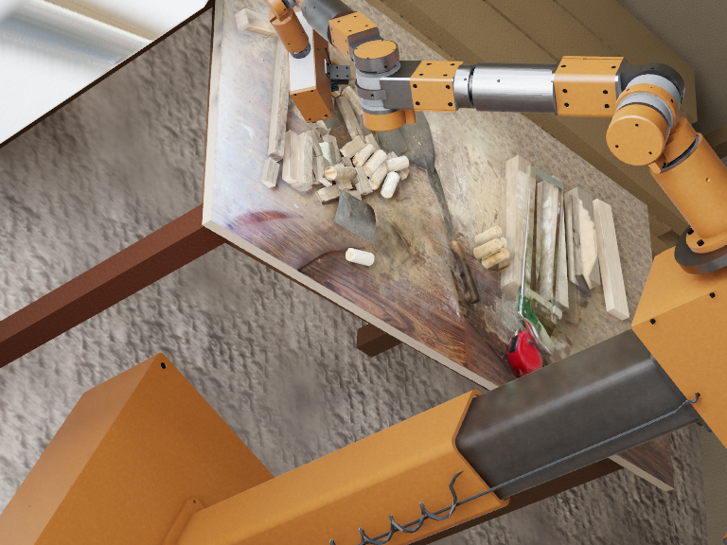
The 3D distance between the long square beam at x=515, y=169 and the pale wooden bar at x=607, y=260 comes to 0.30 meters.
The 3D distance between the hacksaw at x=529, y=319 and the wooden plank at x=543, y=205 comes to 0.32 meters.
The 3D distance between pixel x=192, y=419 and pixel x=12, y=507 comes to 0.35 meters.
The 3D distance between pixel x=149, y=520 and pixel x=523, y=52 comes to 1.88 meters.
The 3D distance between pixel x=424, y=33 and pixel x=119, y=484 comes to 1.63 meters.
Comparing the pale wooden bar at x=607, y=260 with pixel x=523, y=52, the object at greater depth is pixel x=523, y=52.
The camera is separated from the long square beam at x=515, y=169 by 3.47 meters.
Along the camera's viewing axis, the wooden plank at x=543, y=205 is 3.52 meters out.
